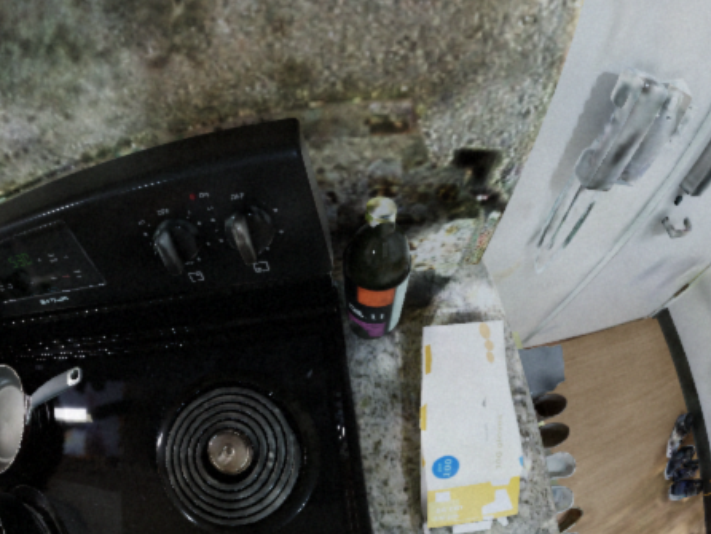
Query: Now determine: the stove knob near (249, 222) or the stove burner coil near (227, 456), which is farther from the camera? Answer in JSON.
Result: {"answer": "stove burner coil"}
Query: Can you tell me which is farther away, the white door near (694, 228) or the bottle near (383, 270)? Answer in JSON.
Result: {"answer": "white door"}
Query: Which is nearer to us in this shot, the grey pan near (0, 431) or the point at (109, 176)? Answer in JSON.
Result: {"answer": "point at (109, 176)"}
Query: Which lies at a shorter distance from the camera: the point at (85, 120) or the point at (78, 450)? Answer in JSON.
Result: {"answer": "point at (85, 120)"}
